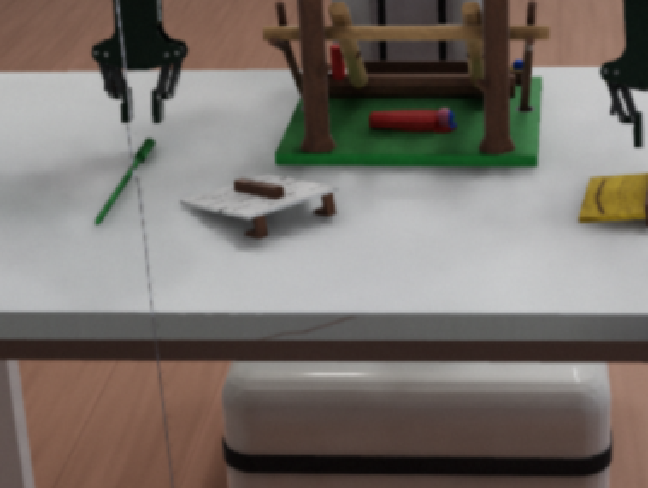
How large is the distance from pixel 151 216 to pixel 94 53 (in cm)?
20.5

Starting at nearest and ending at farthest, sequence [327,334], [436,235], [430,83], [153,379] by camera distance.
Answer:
[327,334] → [436,235] → [430,83] → [153,379]

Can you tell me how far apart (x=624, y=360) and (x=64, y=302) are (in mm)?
455

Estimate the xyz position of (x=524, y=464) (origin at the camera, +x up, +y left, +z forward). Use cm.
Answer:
(-27.9, -25.3, 208.2)

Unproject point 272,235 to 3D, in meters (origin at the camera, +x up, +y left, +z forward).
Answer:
(0.008, 0.044, 1.433)

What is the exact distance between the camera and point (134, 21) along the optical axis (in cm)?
158.0

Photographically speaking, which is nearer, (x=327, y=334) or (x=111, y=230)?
(x=327, y=334)

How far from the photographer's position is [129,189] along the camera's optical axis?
5.071 ft

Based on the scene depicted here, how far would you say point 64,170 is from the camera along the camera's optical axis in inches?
62.89

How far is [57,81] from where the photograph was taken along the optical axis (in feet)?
6.05

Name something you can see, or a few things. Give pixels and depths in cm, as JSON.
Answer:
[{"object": "thatch", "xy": [616, 204], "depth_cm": 143.3}, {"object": "square panel", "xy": [245, 206], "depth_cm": 144.1}, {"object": "ridge pole", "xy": [359, 31], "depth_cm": 154.2}]

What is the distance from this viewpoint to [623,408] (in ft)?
8.45

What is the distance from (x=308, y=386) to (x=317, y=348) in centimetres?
74.2

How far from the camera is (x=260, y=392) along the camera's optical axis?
2.09 metres

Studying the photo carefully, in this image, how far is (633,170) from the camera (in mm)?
1527

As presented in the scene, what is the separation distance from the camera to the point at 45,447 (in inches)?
100.93

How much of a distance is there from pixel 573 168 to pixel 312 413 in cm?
66.6

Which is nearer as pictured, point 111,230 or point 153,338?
point 153,338
